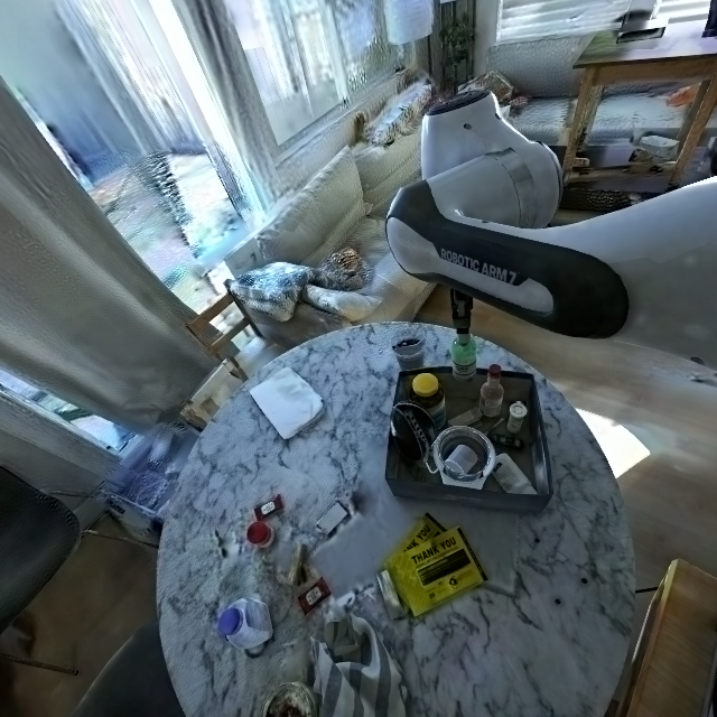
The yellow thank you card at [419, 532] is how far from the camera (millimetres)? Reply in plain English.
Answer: About 722mm from the camera.
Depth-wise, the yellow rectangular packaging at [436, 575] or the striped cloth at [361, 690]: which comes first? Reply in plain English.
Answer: The striped cloth is nearer the lens.
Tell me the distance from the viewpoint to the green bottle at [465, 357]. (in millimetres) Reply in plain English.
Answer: Somewhere near 666mm.
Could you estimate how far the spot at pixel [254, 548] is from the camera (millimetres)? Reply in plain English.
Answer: About 776mm from the camera.
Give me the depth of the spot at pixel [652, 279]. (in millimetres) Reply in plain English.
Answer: Its depth is about 183mm.
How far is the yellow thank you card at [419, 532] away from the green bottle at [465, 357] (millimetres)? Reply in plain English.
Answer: Around 378mm.
